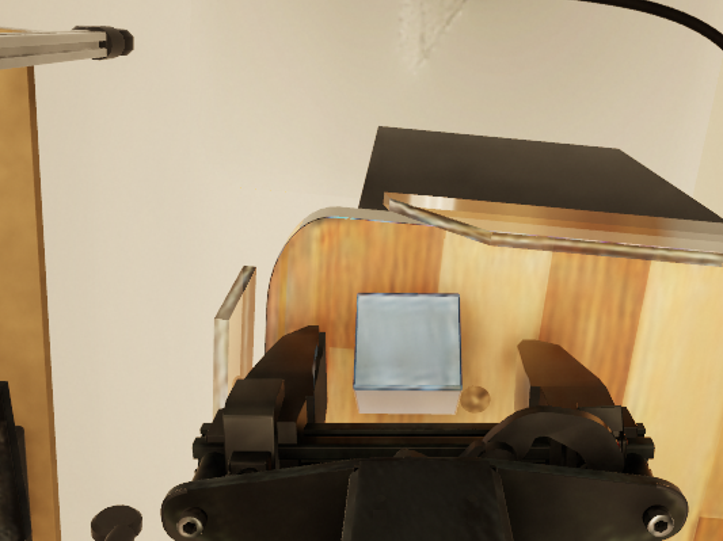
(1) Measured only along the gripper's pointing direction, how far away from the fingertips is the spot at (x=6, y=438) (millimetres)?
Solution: 22 millimetres
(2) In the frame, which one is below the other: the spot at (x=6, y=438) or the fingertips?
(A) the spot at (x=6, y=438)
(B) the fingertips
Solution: (A) the spot at (x=6, y=438)
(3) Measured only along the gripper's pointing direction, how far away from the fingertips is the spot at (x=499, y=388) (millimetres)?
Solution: 14 millimetres
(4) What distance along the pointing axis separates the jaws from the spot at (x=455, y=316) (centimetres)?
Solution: 0.8 centimetres
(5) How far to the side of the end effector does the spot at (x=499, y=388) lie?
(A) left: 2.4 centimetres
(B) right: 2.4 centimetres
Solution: (B) right: 2.4 centimetres
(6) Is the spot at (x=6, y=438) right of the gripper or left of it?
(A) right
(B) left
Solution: (B) left
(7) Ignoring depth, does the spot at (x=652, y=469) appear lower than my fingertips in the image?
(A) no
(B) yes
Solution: (B) yes
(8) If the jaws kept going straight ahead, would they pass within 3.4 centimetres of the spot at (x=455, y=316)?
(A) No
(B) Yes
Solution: (B) Yes
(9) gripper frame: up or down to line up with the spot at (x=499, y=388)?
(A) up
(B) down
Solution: (B) down
